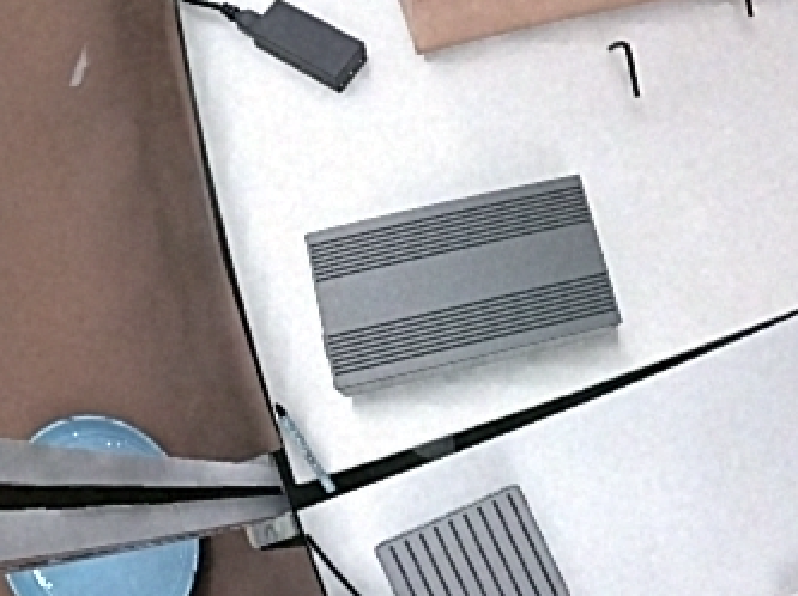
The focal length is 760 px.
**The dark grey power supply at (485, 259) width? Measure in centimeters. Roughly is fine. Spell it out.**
Thirteen centimetres

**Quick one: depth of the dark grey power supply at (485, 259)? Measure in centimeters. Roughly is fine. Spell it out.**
Fifty-nine centimetres

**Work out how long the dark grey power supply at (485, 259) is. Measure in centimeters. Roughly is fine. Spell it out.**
Twenty-three centimetres

